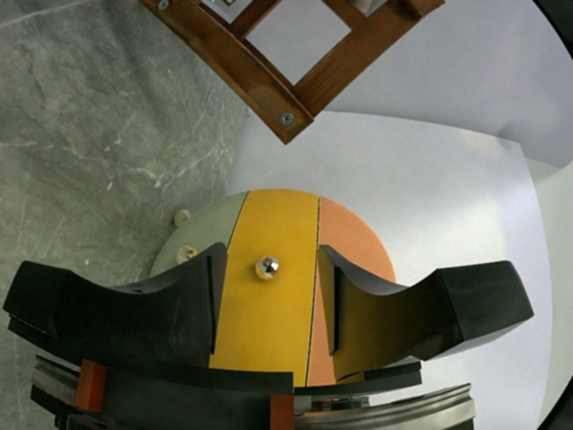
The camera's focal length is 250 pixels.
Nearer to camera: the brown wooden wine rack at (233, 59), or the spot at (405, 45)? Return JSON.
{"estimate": "brown wooden wine rack at (233, 59)"}
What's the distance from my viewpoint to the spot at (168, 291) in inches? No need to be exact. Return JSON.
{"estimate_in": 3}
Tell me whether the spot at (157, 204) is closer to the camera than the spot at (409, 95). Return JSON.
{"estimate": true}
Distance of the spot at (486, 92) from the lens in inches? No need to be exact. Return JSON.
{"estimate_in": 17}
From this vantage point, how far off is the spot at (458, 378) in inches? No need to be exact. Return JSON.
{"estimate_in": 14}
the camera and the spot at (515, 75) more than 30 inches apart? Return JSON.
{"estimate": false}
